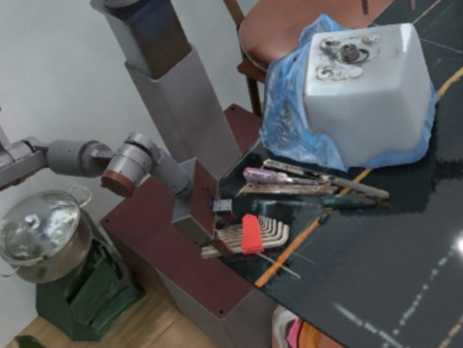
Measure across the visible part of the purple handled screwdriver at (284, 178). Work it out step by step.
Actual size ≈ 19.4 cm
Opposite edges: (243, 172), (329, 186)
Size in pixels = √((329 − 243)² + (186 − 172)²) = 87 px
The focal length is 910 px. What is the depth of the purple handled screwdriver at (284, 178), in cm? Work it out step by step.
Distance = focal length × actual size / size in pixels = 910 × 19.4 / 87 = 202.9 cm
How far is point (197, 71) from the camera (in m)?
2.244
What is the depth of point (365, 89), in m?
1.758
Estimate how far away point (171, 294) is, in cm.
265.3
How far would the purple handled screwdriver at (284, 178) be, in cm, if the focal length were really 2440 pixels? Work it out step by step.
Distance = focal length × actual size / size in pixels = 2440 × 19.4 / 87 = 544.1 cm
